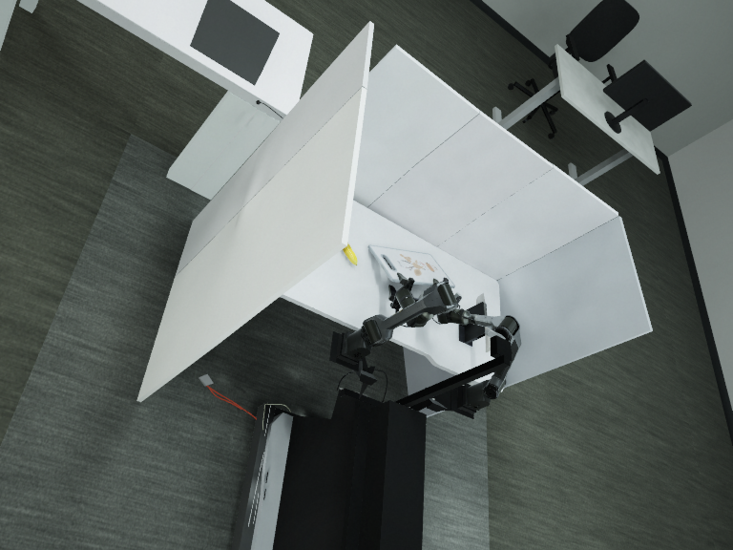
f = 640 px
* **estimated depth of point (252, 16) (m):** 2.82
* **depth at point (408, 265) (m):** 2.67
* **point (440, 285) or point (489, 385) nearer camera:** point (440, 285)
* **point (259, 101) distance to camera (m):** 2.64
